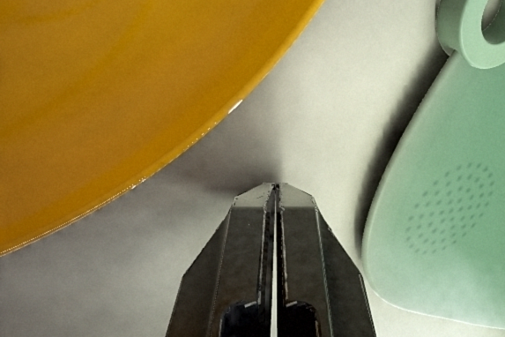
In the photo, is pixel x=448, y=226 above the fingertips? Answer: no
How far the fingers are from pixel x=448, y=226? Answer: 74 mm
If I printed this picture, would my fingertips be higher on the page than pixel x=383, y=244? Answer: yes
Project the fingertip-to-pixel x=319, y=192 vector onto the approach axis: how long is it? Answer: 9 mm
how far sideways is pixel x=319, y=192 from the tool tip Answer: right: 13 mm
